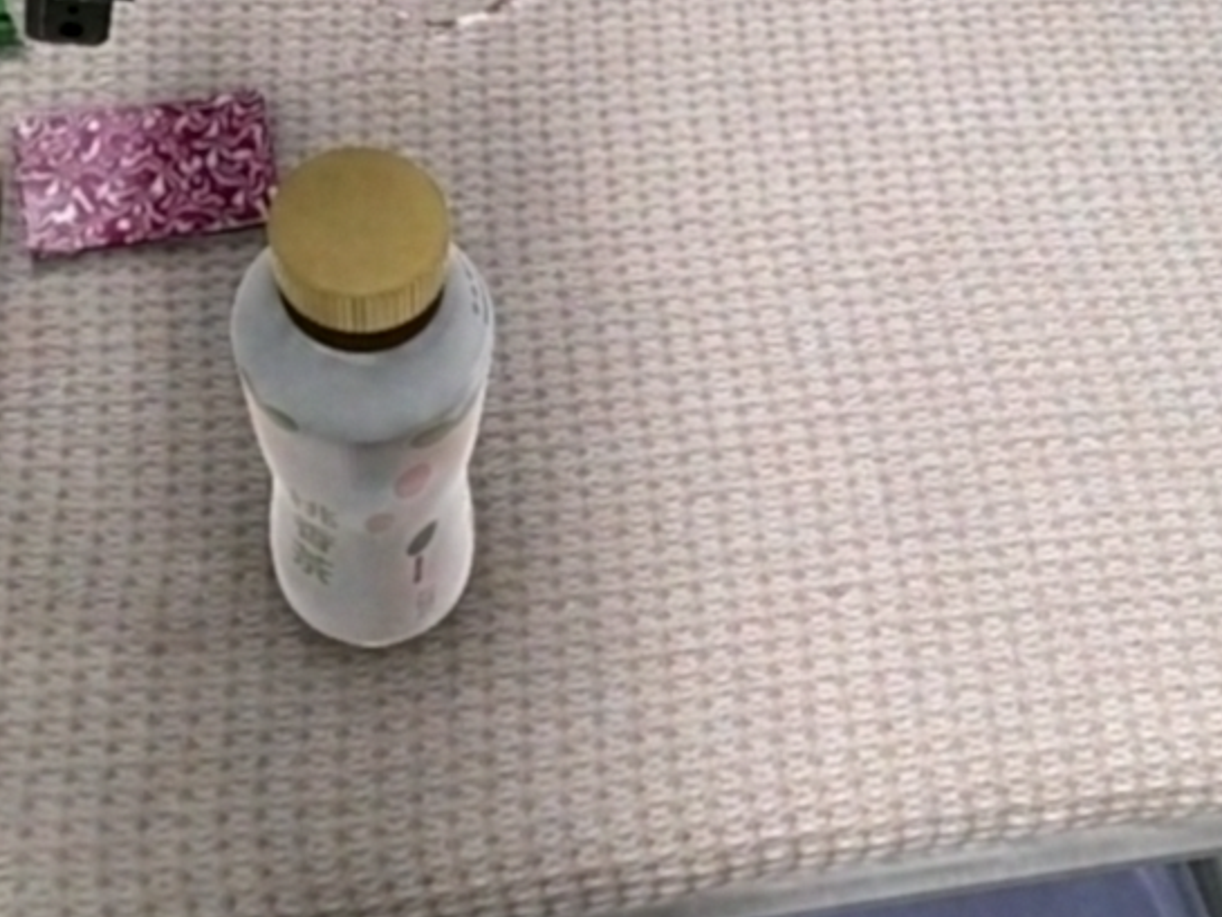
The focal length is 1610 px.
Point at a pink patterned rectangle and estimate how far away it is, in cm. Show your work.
Pixel: (187, 142)
Endpoints: (15, 184), (271, 158)
Size in pixels = √((271 − 15)² + (184 − 158)²) = 257 px
True size ≈ 8.7 cm
Distance from the camera = focal length × true size / size in pixels = 1610 × 8.7 / 257 = 54.5 cm
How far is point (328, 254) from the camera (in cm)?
33.4
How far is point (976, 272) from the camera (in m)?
0.589
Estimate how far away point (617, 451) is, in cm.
54.4
